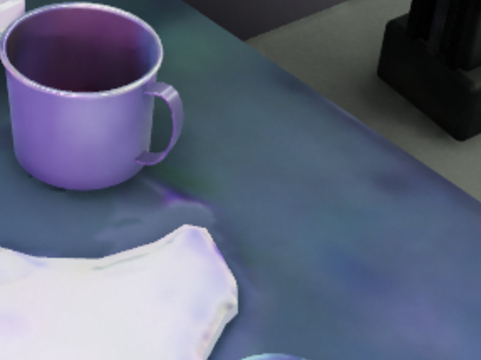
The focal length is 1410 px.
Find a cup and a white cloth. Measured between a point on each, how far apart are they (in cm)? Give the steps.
Cup: pixel (93, 123), depth ≈ 71.7 cm
White cloth: pixel (89, 359), depth ≈ 65.4 cm
Offset in the image plane ≈ 11.6 cm
Depth offset = 71.7 - 65.4 = 6.3 cm
Distance = √(offset in the image plane² + depth offset²) = √(11.6² + 6.3²) = 13.2 cm
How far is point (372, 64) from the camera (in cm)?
178.4
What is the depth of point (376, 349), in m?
0.711
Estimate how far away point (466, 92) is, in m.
1.652
